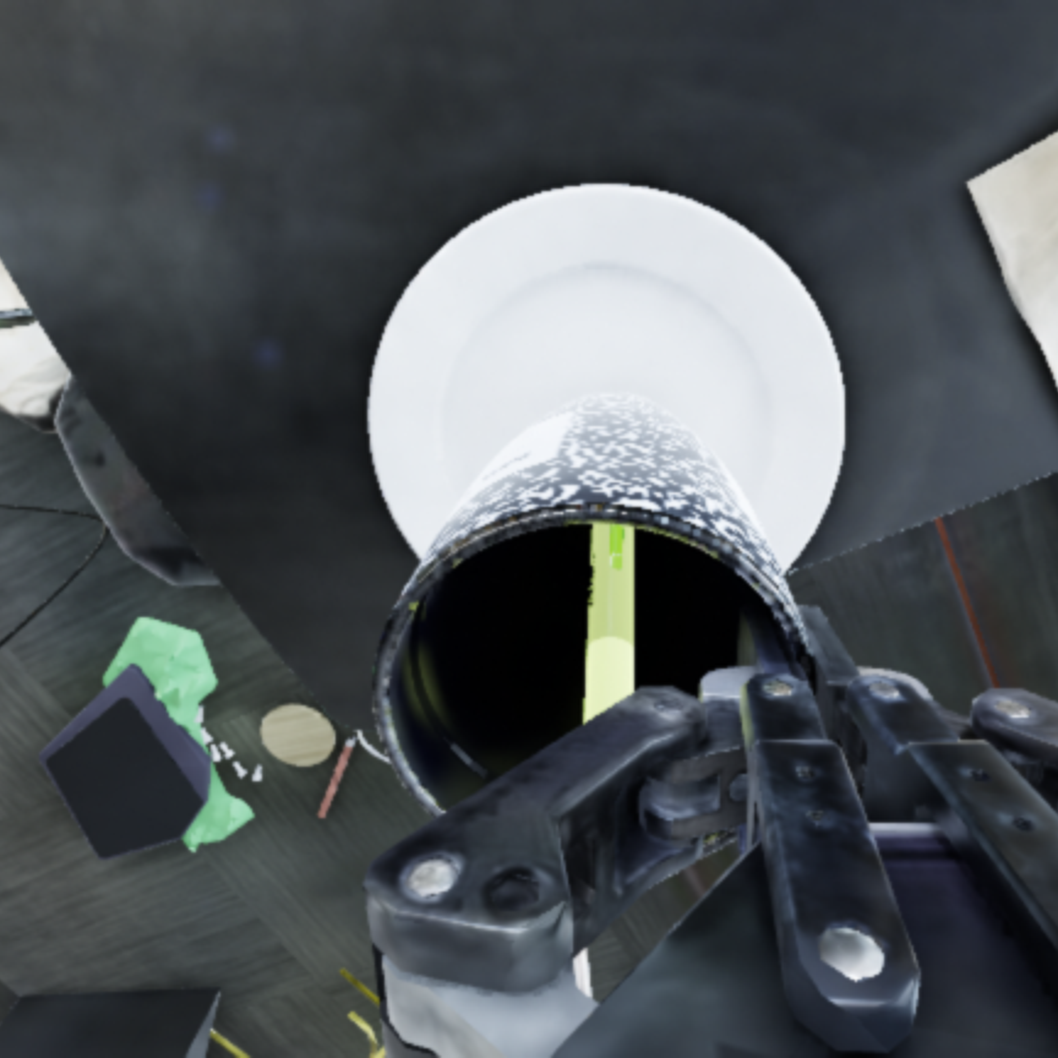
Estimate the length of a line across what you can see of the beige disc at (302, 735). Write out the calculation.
True span ≈ 12.4 cm
Edges: (262, 735), (334, 735)
Apparent span = 334 - 262 = 72 px
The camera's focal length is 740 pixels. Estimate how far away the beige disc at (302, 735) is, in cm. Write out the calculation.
Distance from the camera = focal length * true span / apparent span = 740 * 12.4 / 72 = 127.4 cm
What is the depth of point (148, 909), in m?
1.428
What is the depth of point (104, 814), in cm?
129.6
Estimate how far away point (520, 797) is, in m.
0.096
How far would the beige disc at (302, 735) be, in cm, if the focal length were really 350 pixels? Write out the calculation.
Distance from the camera = focal length * true span / apparent span = 350 * 12.4 / 72 = 60.3 cm
